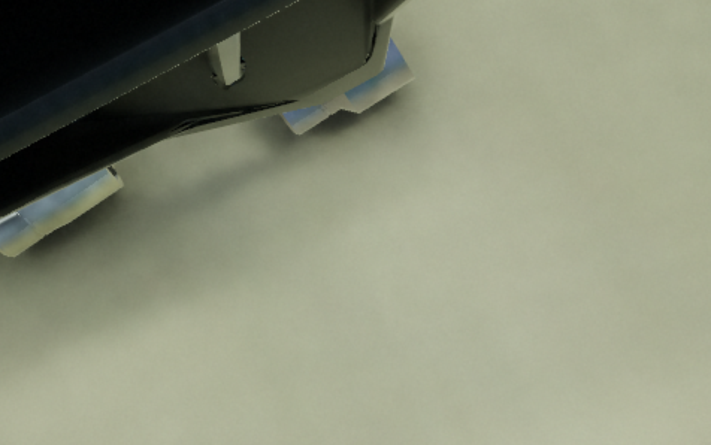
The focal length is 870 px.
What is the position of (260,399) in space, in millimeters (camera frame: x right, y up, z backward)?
(-17, -32, -160)

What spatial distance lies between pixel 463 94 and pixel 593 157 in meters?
0.028

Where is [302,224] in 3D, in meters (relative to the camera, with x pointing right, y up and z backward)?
(-0.010, 0.000, -0.168)

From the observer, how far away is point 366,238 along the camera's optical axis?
6.56 inches

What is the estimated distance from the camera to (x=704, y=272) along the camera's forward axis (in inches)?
6.32

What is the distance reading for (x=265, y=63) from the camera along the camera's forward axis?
0.113 m

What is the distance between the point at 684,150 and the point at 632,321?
0.035m

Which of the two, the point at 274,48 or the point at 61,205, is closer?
the point at 274,48

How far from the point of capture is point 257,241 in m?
0.168

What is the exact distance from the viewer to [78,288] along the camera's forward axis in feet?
0.550

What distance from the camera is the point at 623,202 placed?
0.542 feet

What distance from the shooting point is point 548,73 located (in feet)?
0.568

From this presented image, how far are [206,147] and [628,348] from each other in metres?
0.089

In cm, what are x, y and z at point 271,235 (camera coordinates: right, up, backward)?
(-1.6, -0.2, -16.8)

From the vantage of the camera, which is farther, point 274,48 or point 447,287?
point 447,287

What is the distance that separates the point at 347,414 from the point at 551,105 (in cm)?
7.2

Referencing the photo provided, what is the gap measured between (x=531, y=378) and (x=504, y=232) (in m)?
0.028

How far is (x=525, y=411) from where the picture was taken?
156 mm

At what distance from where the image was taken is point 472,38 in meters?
0.176

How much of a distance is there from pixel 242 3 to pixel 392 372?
108mm
